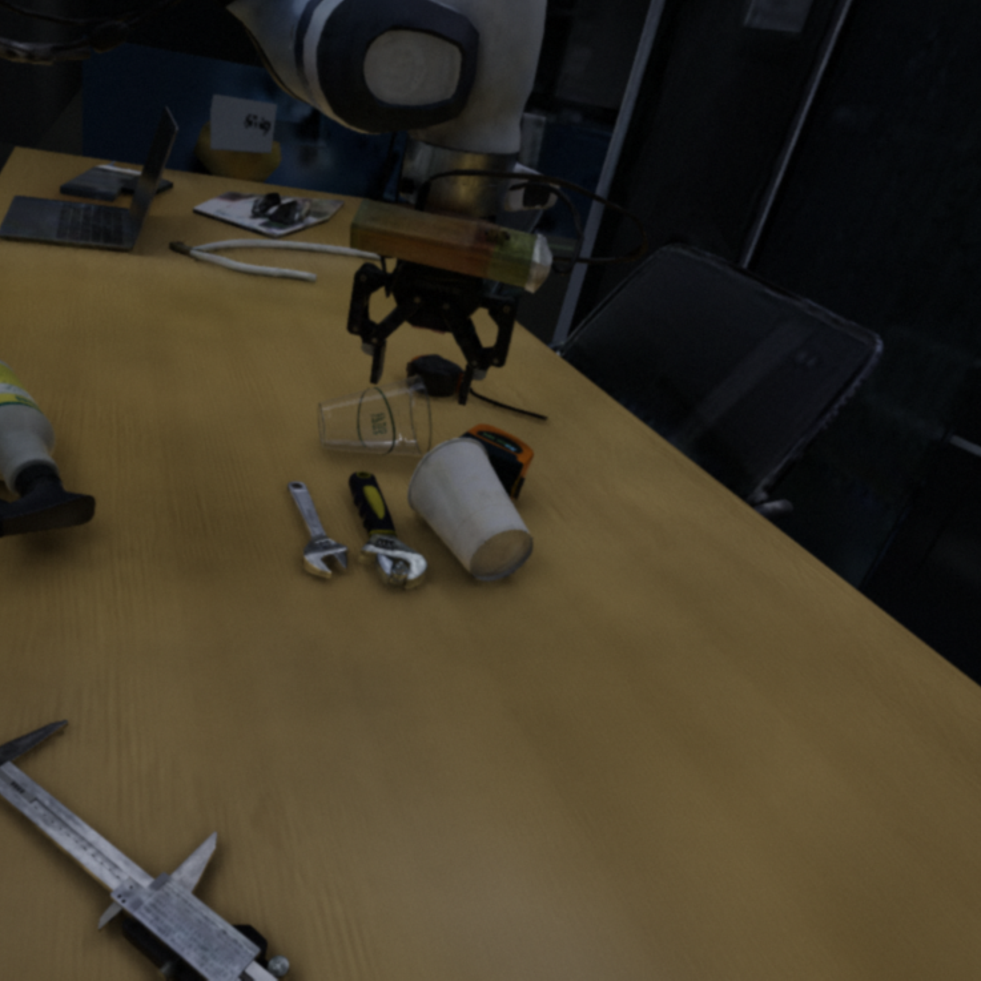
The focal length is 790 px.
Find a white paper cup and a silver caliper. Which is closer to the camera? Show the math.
White paper cup: at (483, 521), depth ≈ 65.2 cm
Silver caliper: at (229, 948), depth ≈ 35.7 cm
Comparison: 35.7 < 65.2
Closer to the camera: silver caliper
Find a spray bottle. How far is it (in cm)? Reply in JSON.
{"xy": [5, 445], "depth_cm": 63.8}
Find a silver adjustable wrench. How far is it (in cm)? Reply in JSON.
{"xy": [320, 555], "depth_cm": 64.9}
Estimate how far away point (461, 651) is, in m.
0.591
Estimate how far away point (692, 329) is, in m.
1.147
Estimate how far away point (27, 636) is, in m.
0.526
